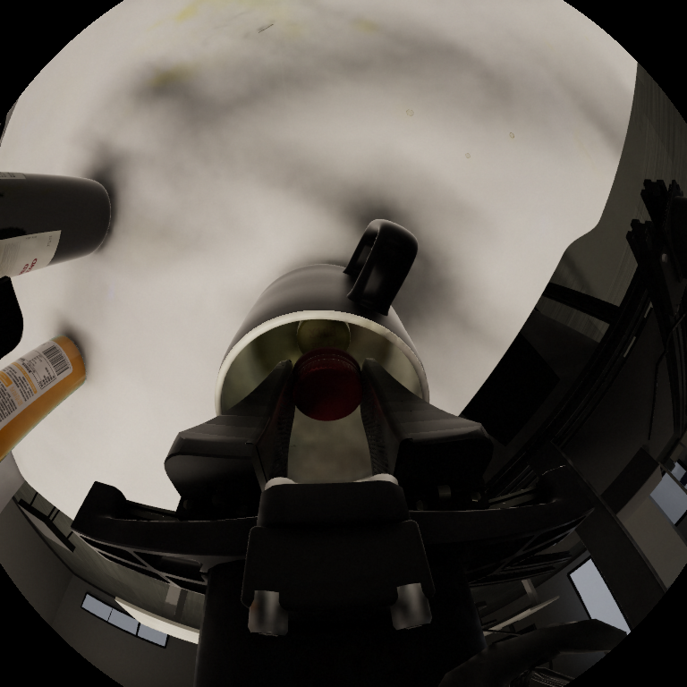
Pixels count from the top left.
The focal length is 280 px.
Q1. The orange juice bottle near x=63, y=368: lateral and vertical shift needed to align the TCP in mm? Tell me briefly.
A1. The offset is 223 millimeters left and 15 millimeters down.

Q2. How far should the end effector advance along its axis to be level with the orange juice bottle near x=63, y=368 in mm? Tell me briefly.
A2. 33 millimeters more.

